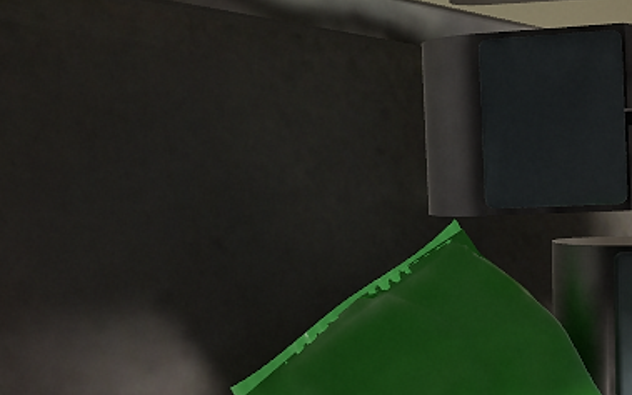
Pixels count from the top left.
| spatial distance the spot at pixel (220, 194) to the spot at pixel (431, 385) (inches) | 2.7 |
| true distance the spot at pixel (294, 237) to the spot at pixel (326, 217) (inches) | 0.3 |
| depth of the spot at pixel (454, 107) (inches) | 4.5 |
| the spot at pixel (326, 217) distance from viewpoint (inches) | 6.8 |
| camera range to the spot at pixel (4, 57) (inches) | 6.2 |
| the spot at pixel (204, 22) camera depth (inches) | 6.9 |
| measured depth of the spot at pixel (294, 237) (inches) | 6.6 |
